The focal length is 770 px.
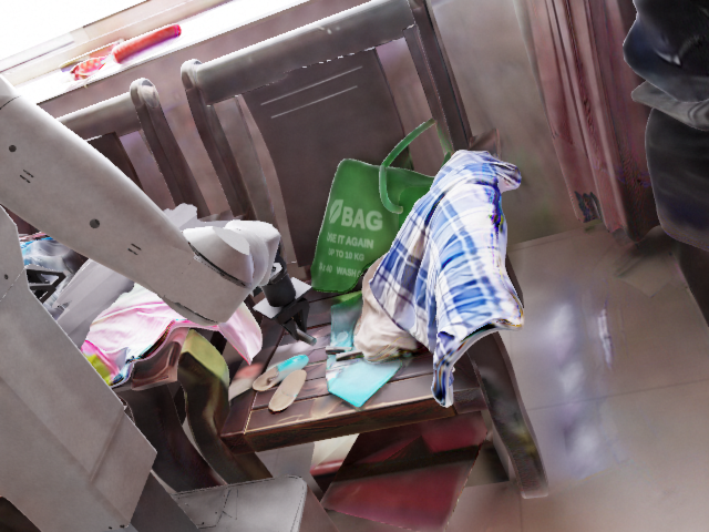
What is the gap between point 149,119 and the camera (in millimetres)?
1872

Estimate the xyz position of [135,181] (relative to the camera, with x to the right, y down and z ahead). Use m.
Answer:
(-0.556, -0.215, 1.956)

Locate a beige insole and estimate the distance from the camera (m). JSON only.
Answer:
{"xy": [295, 381], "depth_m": 1.595}

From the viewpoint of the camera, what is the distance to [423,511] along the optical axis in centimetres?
147.9

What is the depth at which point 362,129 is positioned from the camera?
5.847ft

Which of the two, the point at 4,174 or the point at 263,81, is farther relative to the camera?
the point at 263,81

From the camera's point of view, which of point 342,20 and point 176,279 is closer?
point 176,279

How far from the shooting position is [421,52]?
5.538 ft

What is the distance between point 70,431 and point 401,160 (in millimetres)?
956

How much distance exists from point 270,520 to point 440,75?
0.991m

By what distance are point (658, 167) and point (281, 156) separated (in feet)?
2.801

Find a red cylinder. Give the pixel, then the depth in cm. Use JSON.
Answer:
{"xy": [123, 49], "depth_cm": 202.3}

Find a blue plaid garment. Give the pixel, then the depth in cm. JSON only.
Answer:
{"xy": [472, 217], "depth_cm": 136.2}

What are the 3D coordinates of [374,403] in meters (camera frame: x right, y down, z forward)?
(0.039, 0.262, 1.459)

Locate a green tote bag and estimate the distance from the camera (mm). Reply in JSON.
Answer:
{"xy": [358, 208], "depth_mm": 1748}

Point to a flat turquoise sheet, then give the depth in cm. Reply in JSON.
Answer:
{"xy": [355, 372], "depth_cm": 154.3}

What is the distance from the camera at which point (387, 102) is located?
1.740 meters

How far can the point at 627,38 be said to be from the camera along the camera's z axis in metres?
1.481

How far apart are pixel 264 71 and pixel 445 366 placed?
0.918m

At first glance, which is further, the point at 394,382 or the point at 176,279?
the point at 394,382

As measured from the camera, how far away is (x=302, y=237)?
1.893 meters

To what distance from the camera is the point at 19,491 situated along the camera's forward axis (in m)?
1.209
